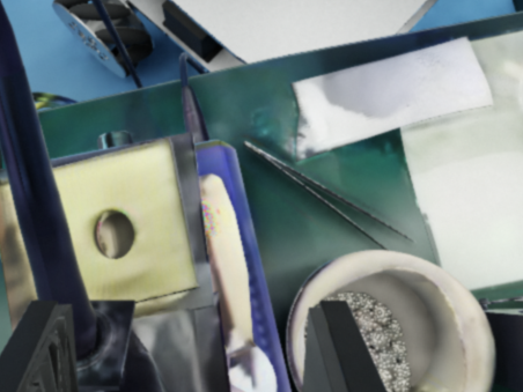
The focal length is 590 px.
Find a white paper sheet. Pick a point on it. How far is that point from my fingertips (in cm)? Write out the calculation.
Where the fingertips would meet: at (189, 350), depth ≈ 14.9 cm
White paper sheet: at (418, 88), depth ≈ 37.5 cm
Ahead = object depth - fingertip depth = 37.5 - 14.9 = 22.6 cm
Right of the fingertips ≈ 13.7 cm
Down from the fingertips ≈ -10.9 cm
Straight-line distance = sqrt(ahead^2 + right^2 + down^2) = sqrt(22.6^2 + 13.7^2 + (-10.9)^2) = 28.6 cm
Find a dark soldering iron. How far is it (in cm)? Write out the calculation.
Pixel: (49, 226)
Edge pixels: (9, 181), (51, 169)
Size in pixels = sqrt((51 - 9)^2 + (181 - 169)^2) = 44 px
Physical size ≈ 1.2 cm
Distance from the camera = focal length * physical size / size in pixels = 590 * 1.2 / 44 = 16.1 cm
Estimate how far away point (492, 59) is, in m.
0.38
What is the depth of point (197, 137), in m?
0.34
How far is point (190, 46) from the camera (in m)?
0.99
